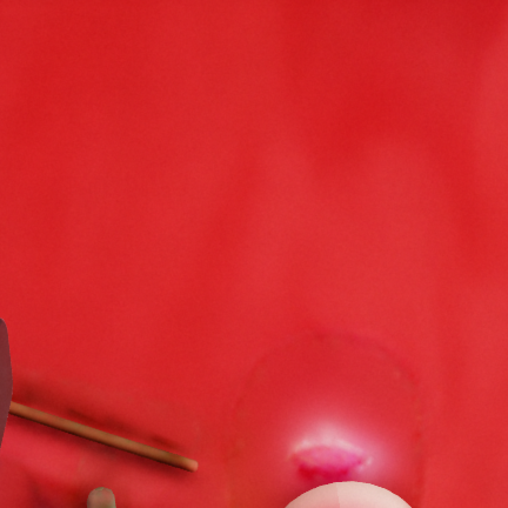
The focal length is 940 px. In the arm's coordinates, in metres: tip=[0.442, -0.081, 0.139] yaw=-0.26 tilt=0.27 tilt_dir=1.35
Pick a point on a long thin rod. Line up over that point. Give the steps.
Long thin rod: pixel (75, 428)
Going straight down, the gripper lands at: (287, 258)
Gap right in the picture: about -0.043 m
Gap up in the picture: about -0.034 m
Picture right, in the arm's axes = (cos(yaw), sin(yaw)) = (cos(-0.26), sin(-0.26)) = (0.966, -0.257)
Picture up, in the arm's axes = (-sin(yaw), cos(yaw)) = (0.257, 0.966)
Move = gap right * picture right + gap up * picture up = -0.043 * (0.966, -0.257) + (-0.034) * (0.257, 0.966) = (-0.050, -0.022) m
New position = tip + move = (0.442, -0.081) + (-0.050, -0.022) = (0.392, -0.103) m
Distance to move = sqrt((-0.050)^2 + (-0.022)^2) = 0.055 m
Lined up already (within 0.02 m)? 0.055 >= 0.02, so no
